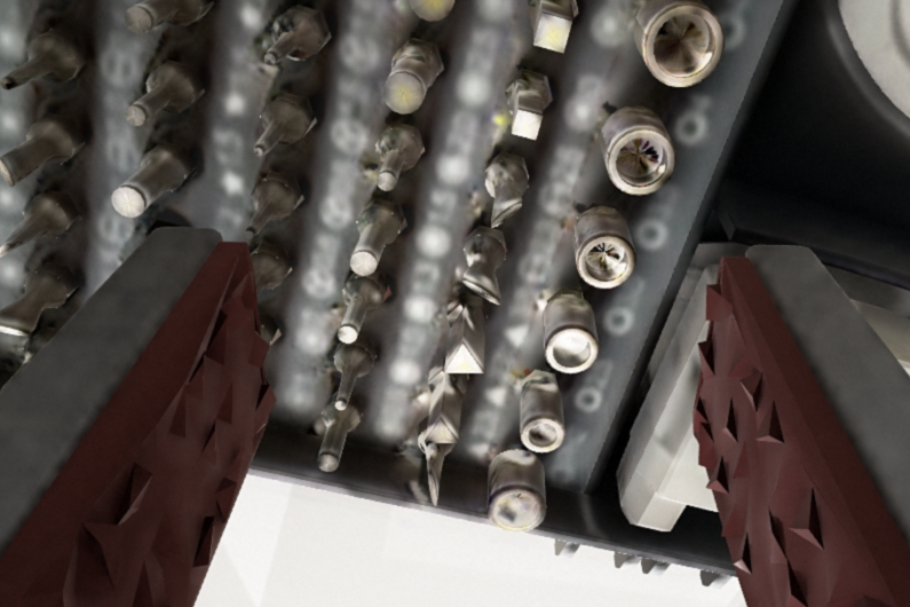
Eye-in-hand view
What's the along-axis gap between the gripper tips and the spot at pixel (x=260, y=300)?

1.1 inches in the pointing direction.

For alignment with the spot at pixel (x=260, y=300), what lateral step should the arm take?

1.0 inches left.

